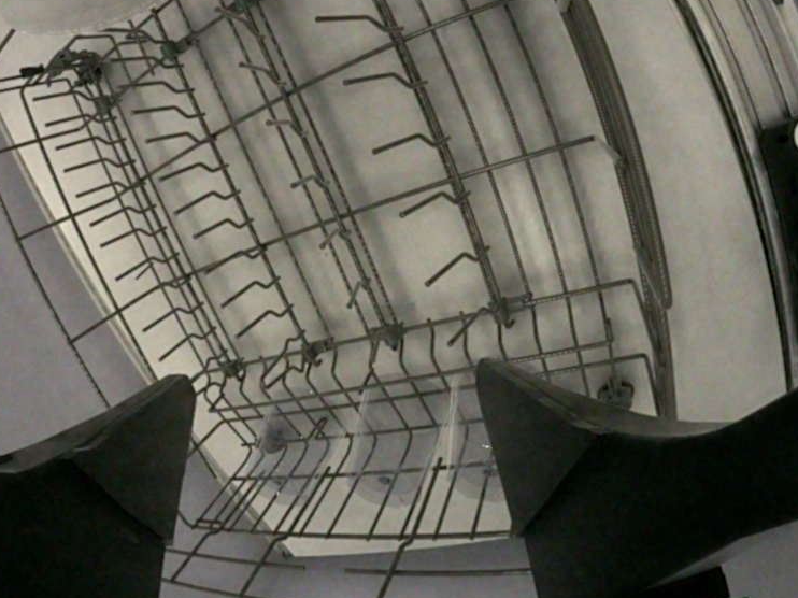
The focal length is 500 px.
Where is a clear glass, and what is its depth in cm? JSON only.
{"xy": [293, 480], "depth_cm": 41.7}
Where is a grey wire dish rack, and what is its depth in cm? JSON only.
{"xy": [602, 85], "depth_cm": 18.1}
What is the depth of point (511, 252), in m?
0.391
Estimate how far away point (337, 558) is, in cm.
74.1
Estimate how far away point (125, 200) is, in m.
0.528
